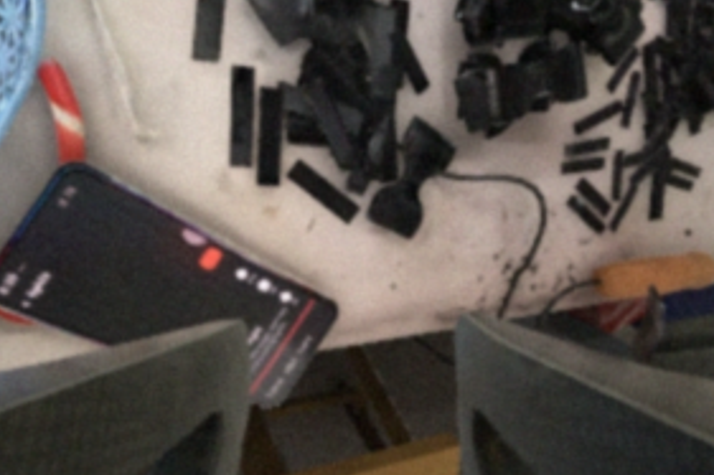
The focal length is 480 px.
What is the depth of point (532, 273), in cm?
34.4
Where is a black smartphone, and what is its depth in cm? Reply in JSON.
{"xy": [138, 265], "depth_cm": 22.6}
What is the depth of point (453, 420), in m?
1.28
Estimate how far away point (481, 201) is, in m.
0.31
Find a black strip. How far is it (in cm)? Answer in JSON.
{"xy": [336, 138], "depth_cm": 25.4}
